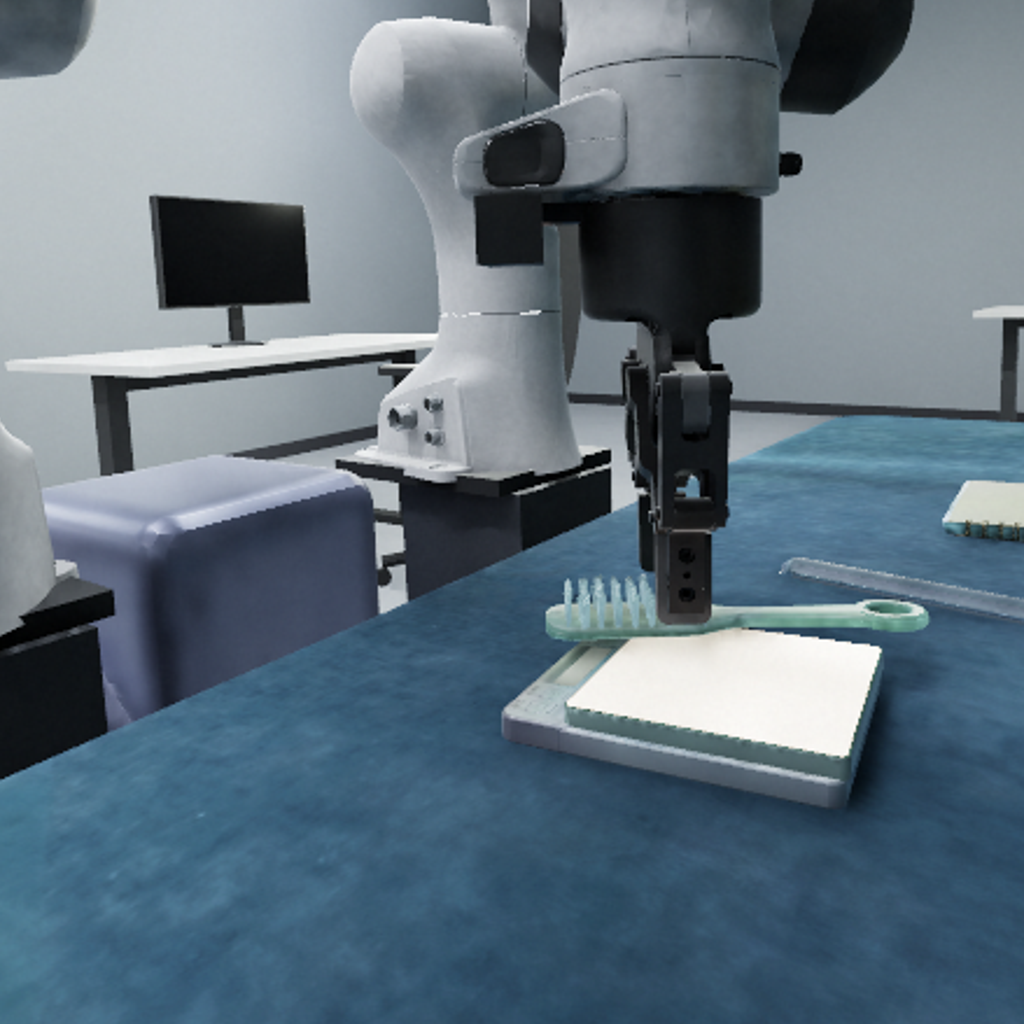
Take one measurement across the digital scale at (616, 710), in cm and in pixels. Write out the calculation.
Physical size: about 12.7 cm
Edge pixels: (550, 667), (867, 731)
Apparent size = sqrt((867 - 550)^2 + (731 - 667)^2) = 323 px
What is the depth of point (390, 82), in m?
0.73
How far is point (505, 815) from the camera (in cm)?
29.9
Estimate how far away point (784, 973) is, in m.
0.23
